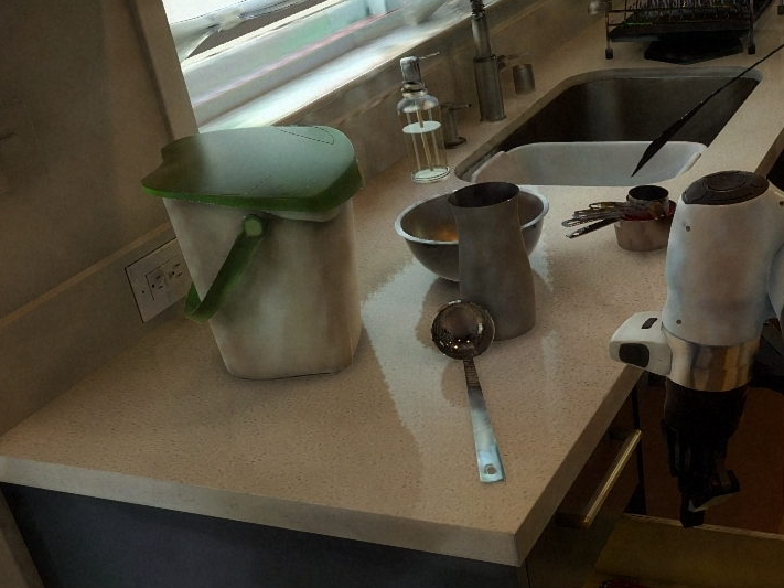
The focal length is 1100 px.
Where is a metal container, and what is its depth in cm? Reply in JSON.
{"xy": [498, 288], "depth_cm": 120.9}
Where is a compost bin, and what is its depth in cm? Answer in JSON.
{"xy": [289, 237], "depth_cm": 110.9}
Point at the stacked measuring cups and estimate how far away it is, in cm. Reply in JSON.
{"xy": [647, 232], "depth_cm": 139.7}
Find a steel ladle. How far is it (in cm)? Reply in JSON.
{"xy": [470, 324], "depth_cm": 123.1}
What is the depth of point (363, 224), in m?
1.631
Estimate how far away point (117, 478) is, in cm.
109.7
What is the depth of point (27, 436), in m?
1.182
